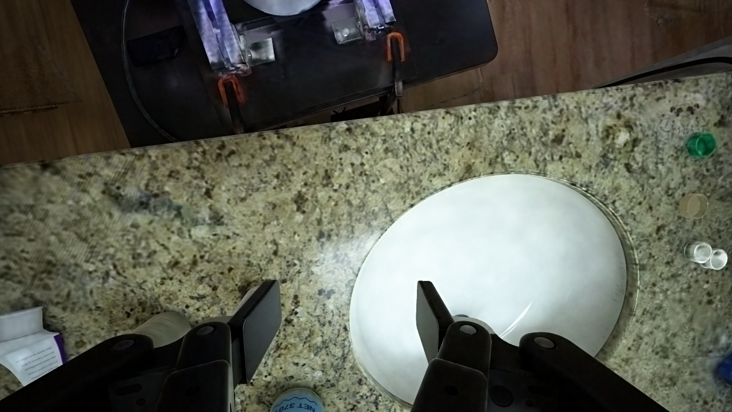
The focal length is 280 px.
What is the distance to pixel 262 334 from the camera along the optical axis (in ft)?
0.34

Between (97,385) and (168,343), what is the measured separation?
280mm

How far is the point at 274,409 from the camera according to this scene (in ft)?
1.06

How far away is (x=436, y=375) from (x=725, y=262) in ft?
2.03

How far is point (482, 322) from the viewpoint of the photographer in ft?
0.31

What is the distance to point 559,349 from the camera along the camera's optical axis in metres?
0.07

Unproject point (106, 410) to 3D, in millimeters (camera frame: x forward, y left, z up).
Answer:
(70, 66, -52)

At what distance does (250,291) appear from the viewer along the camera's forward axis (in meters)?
0.32

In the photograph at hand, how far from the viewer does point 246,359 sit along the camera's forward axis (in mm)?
90

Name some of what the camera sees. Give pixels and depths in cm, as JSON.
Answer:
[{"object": "small green cap", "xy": [701, 141], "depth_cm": 39.5}, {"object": "small round lid", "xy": [692, 209], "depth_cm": 40.2}, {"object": "black cord", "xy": [666, 69], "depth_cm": 47.2}]

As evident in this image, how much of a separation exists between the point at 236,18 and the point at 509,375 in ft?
1.49

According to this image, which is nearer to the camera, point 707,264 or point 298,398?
point 298,398

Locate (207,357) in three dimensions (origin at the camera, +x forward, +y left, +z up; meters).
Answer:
(0.067, 0.039, -0.037)

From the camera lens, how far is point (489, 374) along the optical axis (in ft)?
0.24

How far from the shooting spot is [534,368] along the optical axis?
0.07m

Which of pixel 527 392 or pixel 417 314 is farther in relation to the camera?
pixel 417 314

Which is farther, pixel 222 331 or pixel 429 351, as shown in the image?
pixel 429 351
